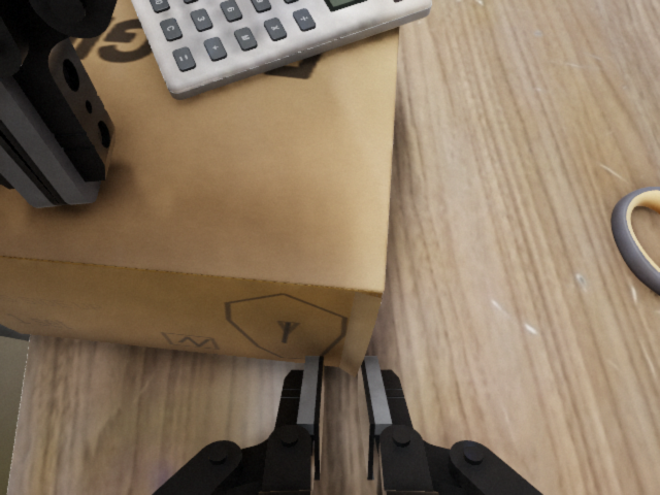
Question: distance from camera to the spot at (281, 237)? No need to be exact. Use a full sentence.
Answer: From the viewpoint of this photo, the spot at (281, 237) is 11 cm away.

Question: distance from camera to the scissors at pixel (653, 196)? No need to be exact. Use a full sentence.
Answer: From the viewpoint of this photo, the scissors at pixel (653, 196) are 21 cm away.

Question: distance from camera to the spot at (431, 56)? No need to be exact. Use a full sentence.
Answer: From the viewpoint of this photo, the spot at (431, 56) is 24 cm away.

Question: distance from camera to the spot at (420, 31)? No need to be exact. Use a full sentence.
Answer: From the viewpoint of this photo, the spot at (420, 31) is 25 cm away.

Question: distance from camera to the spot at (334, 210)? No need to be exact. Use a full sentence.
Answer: From the viewpoint of this photo, the spot at (334, 210) is 12 cm away.

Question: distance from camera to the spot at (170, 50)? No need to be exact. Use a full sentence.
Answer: From the viewpoint of this photo, the spot at (170, 50) is 12 cm away.

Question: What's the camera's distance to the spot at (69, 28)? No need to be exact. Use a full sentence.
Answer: The photo places the spot at (69, 28) at a depth of 7 cm.

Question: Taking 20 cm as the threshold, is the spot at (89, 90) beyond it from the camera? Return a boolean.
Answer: false

